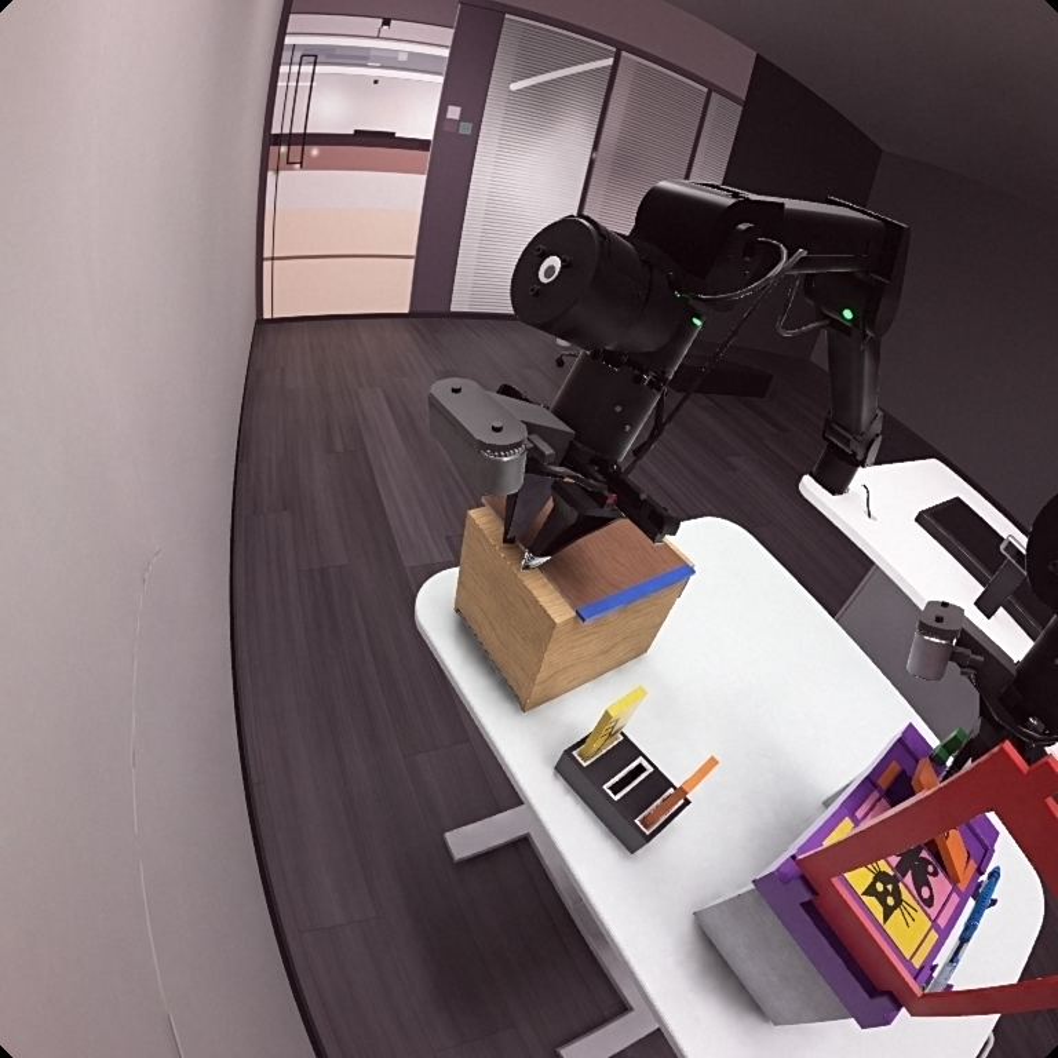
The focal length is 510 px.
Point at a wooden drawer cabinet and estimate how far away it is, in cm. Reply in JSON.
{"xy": [528, 666], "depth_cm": 37.2}
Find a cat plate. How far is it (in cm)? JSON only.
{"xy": [898, 926], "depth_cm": 17.5}
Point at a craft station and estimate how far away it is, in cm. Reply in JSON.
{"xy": [781, 948], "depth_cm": 20.7}
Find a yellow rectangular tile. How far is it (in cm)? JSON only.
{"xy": [612, 719], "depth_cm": 30.4}
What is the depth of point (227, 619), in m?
1.06
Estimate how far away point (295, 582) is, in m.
1.28
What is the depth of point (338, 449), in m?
1.80
